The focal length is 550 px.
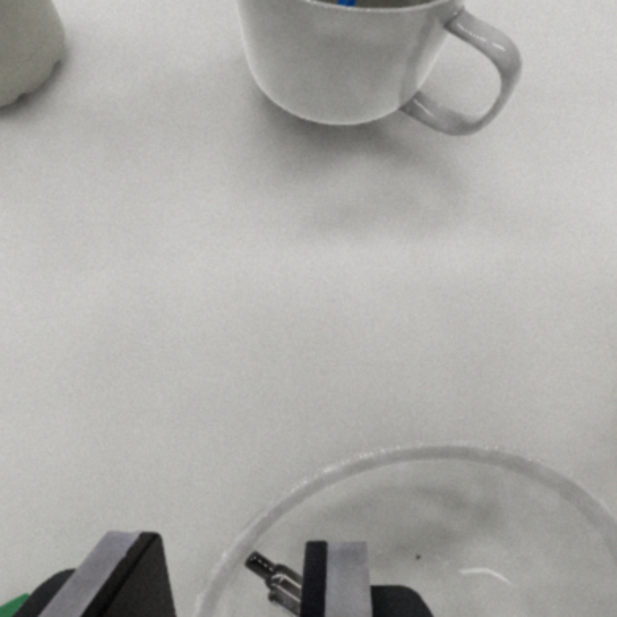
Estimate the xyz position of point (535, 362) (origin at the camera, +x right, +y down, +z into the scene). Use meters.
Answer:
(0.104, 0.022, 0.237)

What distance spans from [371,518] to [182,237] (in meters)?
0.146

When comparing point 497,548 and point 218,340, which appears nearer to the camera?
point 497,548

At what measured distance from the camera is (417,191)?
256mm

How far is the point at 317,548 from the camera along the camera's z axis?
59mm

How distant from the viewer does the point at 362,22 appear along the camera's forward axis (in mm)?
171

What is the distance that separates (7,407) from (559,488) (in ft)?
0.742

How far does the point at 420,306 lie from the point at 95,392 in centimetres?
14.7

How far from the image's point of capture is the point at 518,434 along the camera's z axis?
228 millimetres

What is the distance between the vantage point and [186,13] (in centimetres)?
28.3

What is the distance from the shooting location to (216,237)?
9.69 inches

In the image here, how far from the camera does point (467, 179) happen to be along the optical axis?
0.852ft

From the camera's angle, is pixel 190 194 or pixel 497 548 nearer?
pixel 497 548

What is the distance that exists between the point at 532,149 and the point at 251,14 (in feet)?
0.524

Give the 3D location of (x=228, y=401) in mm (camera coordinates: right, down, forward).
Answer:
(-34, 38, 227)

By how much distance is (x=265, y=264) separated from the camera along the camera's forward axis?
0.799 ft

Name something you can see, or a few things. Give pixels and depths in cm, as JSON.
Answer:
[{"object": "mug", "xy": [340, 52], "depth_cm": 18.7}]

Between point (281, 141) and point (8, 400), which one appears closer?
point (8, 400)
